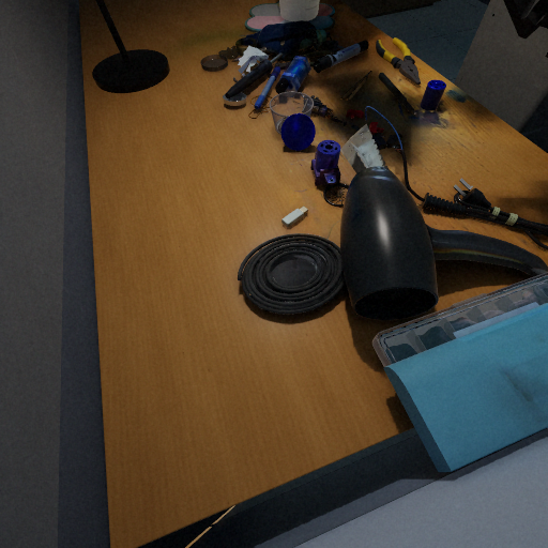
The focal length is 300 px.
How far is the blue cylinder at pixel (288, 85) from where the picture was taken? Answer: 494 millimeters
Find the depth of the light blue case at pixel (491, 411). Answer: 211 millimeters
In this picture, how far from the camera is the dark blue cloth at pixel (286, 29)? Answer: 581 millimeters
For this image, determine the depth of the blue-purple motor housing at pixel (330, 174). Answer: 378 millimeters
